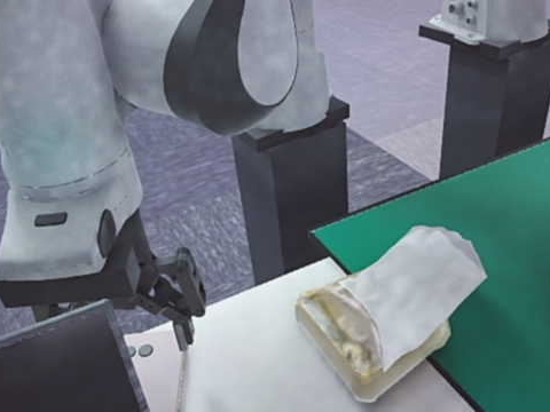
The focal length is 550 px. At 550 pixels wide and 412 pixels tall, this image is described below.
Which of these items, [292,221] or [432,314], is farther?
[292,221]

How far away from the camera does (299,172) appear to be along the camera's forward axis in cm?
86.9

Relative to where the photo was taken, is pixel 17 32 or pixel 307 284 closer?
pixel 17 32

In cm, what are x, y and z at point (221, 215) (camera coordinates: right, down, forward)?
(-20.1, 3.7, 204.1)

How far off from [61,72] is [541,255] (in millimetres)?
538

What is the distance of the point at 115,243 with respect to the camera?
0.394 m

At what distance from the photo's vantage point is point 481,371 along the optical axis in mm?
507

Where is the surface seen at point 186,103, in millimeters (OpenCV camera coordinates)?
(-55, -64, 336)

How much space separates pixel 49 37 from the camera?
30.4 centimetres

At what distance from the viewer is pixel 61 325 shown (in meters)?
0.263

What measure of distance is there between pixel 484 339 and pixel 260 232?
513mm

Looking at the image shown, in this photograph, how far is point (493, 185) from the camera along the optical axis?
2.426 ft

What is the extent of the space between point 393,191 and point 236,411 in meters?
1.650

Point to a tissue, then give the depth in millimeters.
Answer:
(425, 271), 545 millimeters

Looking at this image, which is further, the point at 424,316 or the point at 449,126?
the point at 449,126

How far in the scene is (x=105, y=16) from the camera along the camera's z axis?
1.177ft

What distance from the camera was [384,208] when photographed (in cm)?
72.1

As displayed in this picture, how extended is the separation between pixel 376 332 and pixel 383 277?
69mm
